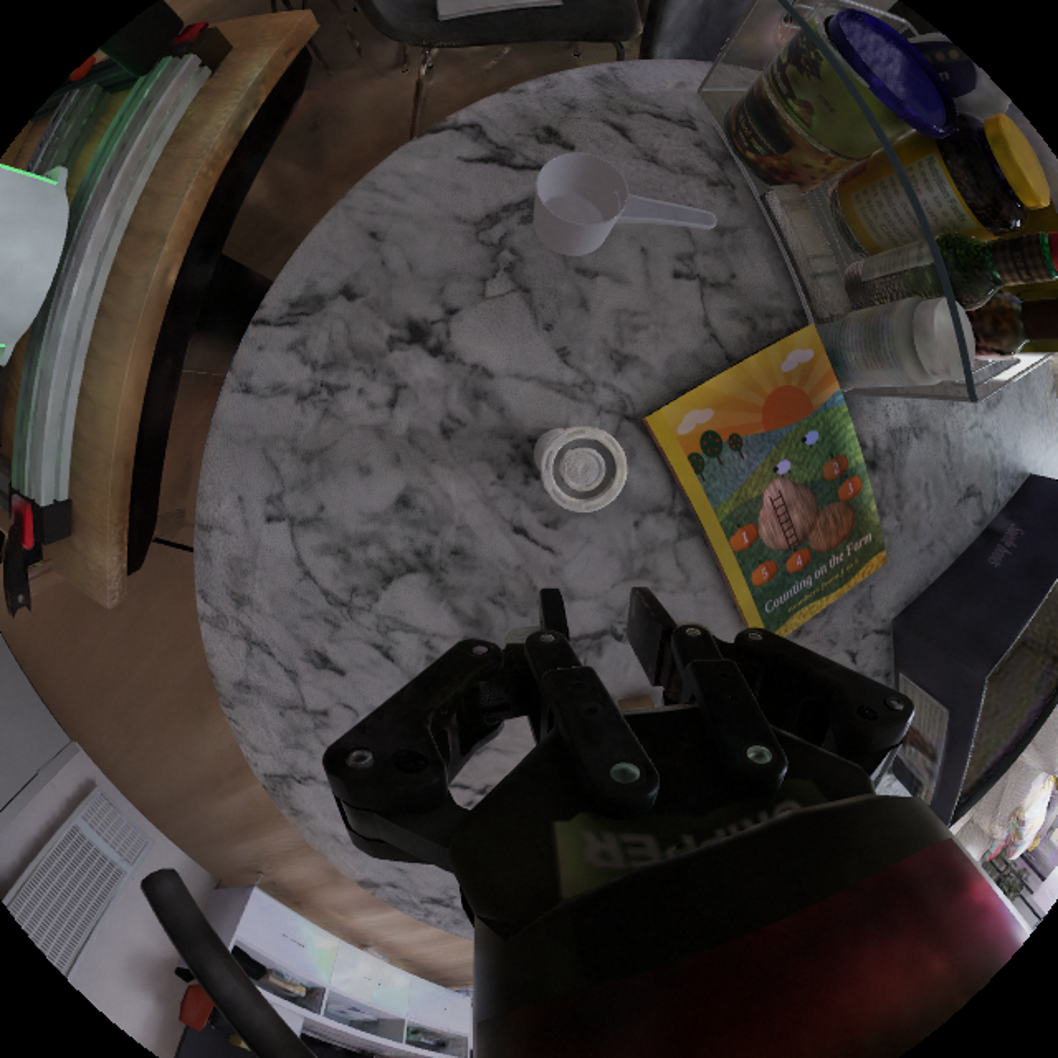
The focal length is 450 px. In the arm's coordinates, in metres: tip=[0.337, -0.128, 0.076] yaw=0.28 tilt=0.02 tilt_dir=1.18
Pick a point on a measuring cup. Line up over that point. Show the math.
Measuring cup: pixel (581, 187)
Spot straight below the gripper: (561, 539)
Offset right in the image ≈ 0.008 m
Offset up in the image ≈ 0.214 m
Image right, in the arm's axes = (cos(yaw), sin(yaw)) = (cos(0.28), sin(0.28)) = (0.961, 0.276)
Image up, in the arm's axes = (-sin(yaw), cos(yaw)) = (-0.276, 0.961)
Move = offset right × image right + offset up × image up = 0.008 × (0.961, 0.276) + 0.214 × (-0.276, 0.961) = (-0.051, 0.208) m
Goal = tip + move = (0.337, -0.128) + (-0.051, 0.208) = (0.286, 0.080) m
Length of the move = √((-0.051)² + 0.208²) = 0.214 m
Already lined up (within 0.02 m)? 0.214 ≥ 0.02, so no
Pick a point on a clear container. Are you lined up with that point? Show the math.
Clear container: pixel (847, 176)
Spot straight below the gripper: (561, 539)
Offset right in the image ≈ 0.139 m
Offset up in the image ≈ 0.216 m
Image right, in the arm's axes = (cos(yaw), sin(yaw)) = (cos(0.28), sin(0.28)) = (0.961, 0.276)
Image up, in the arm's axes = (-sin(yaw), cos(yaw)) = (-0.276, 0.961)
Move = offset right × image right + offset up × image up = 0.139 × (0.961, 0.276) + 0.216 × (-0.276, 0.961) = (0.074, 0.246) m
Goal = tip + move = (0.337, -0.128) + (0.074, 0.246) = (0.411, 0.118) m
Length of the move = √(0.074² + 0.246²) = 0.257 m
Lined up (within 0.02 m)? 0.257 ≥ 0.02, so no
